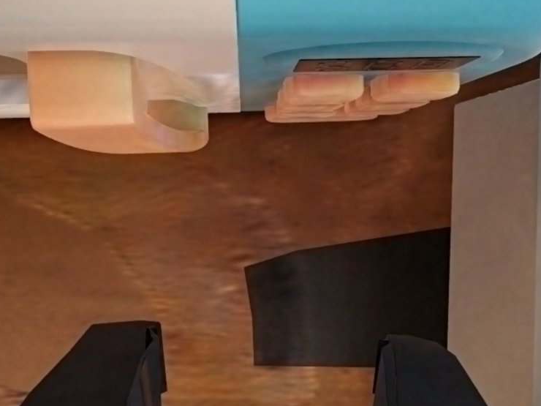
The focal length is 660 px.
Input: Please report the distance between the lens and point x=415, y=208.
Output: 9.6 inches
Input: Please report the distance between the lens and point x=434, y=306.
Output: 9.6 inches
Input: Please report the distance between the lens and point x=358, y=286.
Output: 9.6 inches
Input: Please report the distance between the lens and point x=444, y=254.
Output: 9.6 inches
Input: Please report the distance between the lens and point x=385, y=357.
Output: 4.1 inches
Input: Please report the distance between the lens and point x=411, y=123.
Output: 9.5 inches
Input: Please tell me the depth of point x=99, y=336 as seen from the camera.
Output: 4.2 inches
